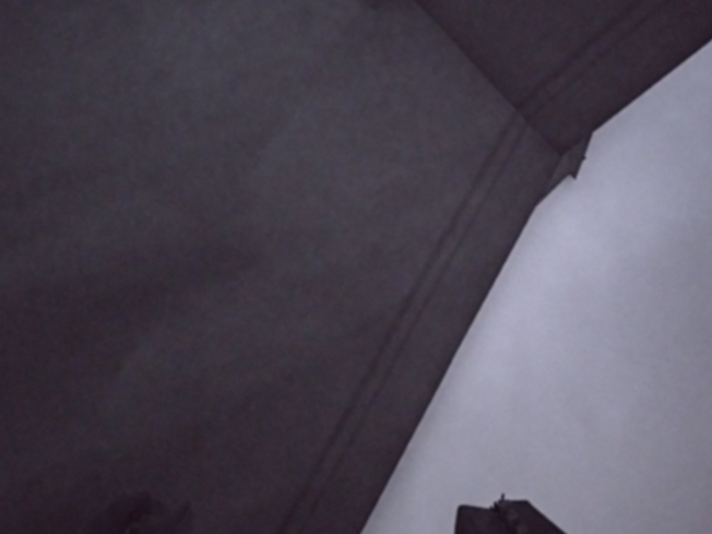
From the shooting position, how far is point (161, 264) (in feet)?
0.462

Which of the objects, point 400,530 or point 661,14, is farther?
point 400,530

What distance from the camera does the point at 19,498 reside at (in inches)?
5.19

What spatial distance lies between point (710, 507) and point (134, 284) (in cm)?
18.5

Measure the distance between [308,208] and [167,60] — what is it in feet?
0.137

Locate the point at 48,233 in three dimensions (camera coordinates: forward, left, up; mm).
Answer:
(132, 58, 6)

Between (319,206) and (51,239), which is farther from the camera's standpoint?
(319,206)

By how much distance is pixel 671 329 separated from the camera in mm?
209

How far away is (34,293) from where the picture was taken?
13.2cm

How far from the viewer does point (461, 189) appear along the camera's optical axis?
168mm

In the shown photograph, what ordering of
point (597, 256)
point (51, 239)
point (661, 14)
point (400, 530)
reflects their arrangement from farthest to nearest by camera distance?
1. point (597, 256)
2. point (400, 530)
3. point (661, 14)
4. point (51, 239)

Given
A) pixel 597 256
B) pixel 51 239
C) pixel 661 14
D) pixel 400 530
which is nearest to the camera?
pixel 51 239

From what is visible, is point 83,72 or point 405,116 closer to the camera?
point 83,72

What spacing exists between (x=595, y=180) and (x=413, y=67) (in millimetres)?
67

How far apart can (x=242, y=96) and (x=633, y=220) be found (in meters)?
0.120

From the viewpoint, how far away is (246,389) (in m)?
0.148

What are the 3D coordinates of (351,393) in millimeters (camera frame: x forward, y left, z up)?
(158, 1, -28)

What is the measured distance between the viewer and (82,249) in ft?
0.442

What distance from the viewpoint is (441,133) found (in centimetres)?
16.6

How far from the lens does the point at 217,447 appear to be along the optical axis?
146 millimetres

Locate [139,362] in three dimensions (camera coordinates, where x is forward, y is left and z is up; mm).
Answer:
(139, 43, -19)

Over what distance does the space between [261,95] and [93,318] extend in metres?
0.057

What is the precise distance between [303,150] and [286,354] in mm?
44
